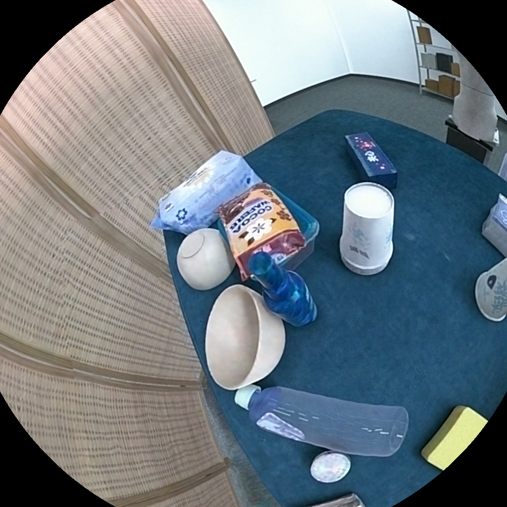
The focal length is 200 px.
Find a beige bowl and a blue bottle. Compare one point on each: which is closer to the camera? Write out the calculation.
Beige bowl: at (237, 319), depth ≈ 25.9 cm
Blue bottle: at (288, 295), depth ≈ 15.5 cm
Compare the depths: 15.5 < 25.9
Answer: blue bottle
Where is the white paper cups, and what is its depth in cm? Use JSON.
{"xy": [369, 238], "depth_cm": 18.1}
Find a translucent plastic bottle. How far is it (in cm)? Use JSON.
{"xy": [354, 433], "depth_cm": 10.4}
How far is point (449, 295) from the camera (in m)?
0.162
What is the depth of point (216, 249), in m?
0.312
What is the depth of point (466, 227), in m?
0.182
